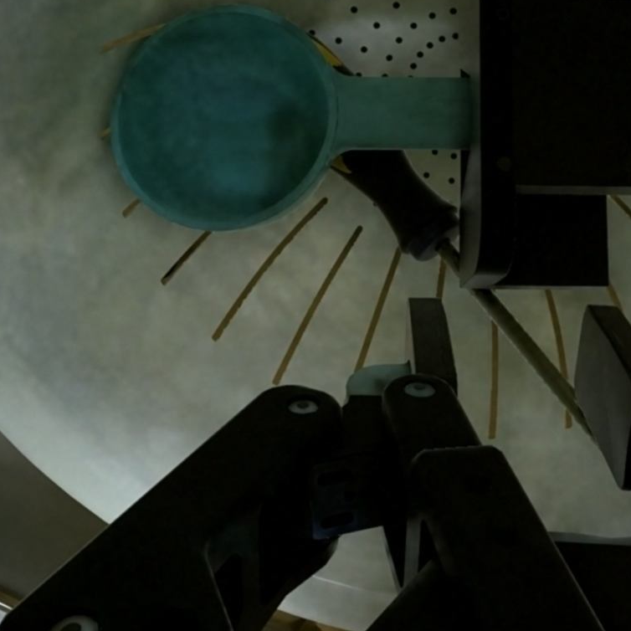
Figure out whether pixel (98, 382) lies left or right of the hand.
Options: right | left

left

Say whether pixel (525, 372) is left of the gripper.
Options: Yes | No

No

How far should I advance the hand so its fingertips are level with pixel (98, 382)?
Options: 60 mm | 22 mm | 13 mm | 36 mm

60 mm

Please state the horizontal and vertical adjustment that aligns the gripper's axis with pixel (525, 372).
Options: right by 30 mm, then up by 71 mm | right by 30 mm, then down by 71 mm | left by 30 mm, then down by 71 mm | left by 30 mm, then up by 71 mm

right by 30 mm, then down by 71 mm

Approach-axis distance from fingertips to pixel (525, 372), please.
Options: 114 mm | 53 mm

114 mm

